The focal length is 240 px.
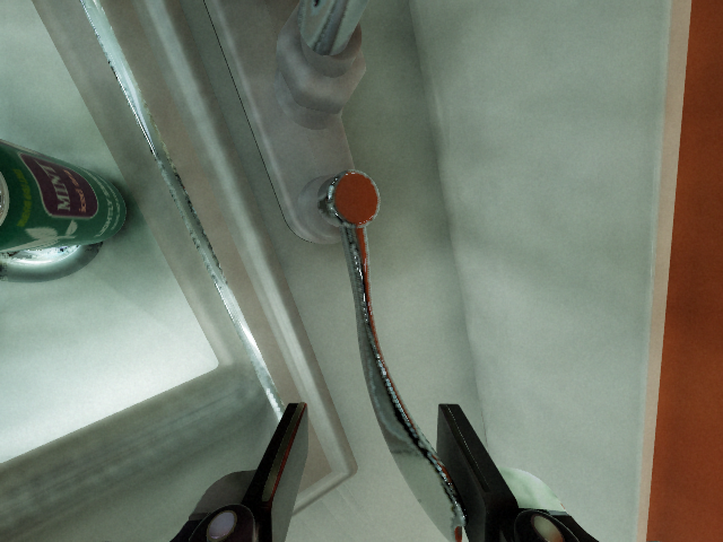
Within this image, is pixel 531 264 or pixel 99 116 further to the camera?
pixel 99 116

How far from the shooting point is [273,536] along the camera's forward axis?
5.6cm

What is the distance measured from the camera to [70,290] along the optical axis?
19.0 centimetres

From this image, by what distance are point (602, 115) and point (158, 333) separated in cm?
31.6

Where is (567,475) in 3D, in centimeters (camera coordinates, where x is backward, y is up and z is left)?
(-16.6, -13.9, -14.0)

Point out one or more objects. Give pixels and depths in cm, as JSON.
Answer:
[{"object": "faucet handle", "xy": [429, 488], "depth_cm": 7.0}]

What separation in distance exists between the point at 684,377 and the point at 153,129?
25.6 cm

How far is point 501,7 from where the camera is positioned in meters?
0.106

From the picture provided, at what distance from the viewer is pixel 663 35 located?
0.073 meters

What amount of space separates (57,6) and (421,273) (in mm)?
304

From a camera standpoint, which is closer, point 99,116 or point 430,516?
point 430,516

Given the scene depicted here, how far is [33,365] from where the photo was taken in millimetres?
188

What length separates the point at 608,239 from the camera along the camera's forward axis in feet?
0.333

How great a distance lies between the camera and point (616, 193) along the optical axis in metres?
0.094

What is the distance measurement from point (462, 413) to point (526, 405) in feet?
0.441

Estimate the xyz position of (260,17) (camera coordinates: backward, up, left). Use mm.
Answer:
(-100, 104, 41)

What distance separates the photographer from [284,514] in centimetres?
6.4

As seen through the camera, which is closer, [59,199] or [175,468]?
[59,199]
